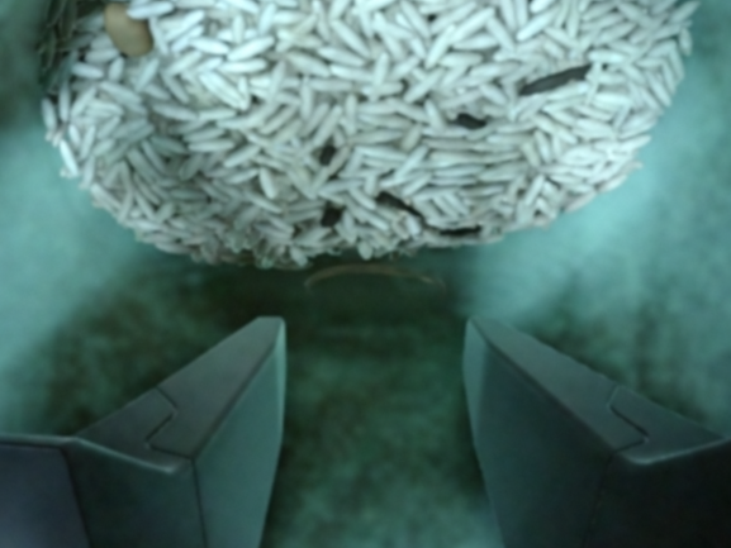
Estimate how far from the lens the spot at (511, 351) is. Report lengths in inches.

The distance from the camera to the spot at (511, 351) is 3.6 inches.

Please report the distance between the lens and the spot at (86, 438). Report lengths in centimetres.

The camera sees the spot at (86, 438) at a depth of 6.1 centimetres.

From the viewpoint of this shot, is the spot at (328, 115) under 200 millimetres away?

yes

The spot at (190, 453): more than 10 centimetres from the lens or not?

no

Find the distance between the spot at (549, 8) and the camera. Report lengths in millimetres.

Measured from the camera, the spot at (549, 8) is 77 millimetres away.

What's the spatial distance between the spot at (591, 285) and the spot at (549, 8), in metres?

The actual distance between the spot at (591, 285) and the spot at (549, 8) is close to 0.053 metres.

